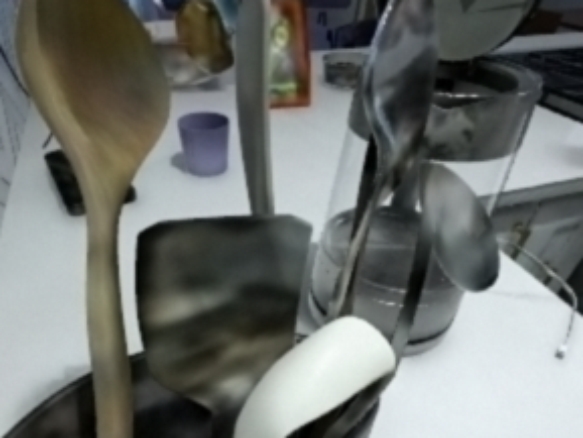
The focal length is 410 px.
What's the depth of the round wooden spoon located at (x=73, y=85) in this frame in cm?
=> approximately 17.2 cm
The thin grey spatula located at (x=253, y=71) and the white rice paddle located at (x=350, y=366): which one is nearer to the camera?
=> the white rice paddle
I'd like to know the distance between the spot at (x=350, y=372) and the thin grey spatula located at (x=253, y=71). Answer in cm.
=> approximately 13.7 cm
